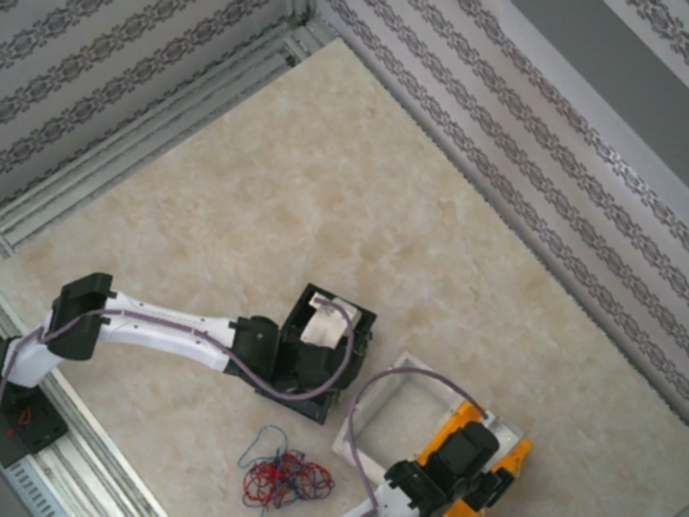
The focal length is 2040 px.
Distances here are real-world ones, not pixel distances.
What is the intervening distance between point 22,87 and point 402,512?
3.075ft

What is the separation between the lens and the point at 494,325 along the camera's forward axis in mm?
3166

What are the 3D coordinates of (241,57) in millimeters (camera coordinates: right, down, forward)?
(-175, -340, 3445)

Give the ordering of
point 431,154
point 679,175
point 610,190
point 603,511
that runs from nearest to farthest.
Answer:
point 679,175 < point 610,190 < point 603,511 < point 431,154

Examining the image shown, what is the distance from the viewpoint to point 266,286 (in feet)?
10.528

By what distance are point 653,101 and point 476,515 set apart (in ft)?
6.456

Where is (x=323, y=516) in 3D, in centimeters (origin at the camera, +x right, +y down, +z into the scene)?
(-3.1, 38.5, 304.6)

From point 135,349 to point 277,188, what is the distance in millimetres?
353

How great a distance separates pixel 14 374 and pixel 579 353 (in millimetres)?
861

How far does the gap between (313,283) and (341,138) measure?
10.29 inches

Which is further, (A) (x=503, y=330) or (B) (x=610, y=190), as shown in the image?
(A) (x=503, y=330)

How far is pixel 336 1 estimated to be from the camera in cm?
333.9

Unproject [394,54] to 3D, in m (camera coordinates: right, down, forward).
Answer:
(0.080, -0.325, 3.256)

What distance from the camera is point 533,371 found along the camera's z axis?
3.131m

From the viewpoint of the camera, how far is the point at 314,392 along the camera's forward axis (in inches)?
106.78

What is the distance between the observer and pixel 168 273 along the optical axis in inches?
126.96

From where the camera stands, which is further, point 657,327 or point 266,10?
point 266,10

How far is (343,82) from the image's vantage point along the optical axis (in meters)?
3.360

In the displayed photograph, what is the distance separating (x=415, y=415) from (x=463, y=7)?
63.6 cm

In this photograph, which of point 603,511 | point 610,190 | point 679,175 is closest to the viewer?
point 679,175

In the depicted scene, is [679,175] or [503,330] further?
[503,330]

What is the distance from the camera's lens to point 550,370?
3131 millimetres

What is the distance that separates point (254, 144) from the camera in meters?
3.317
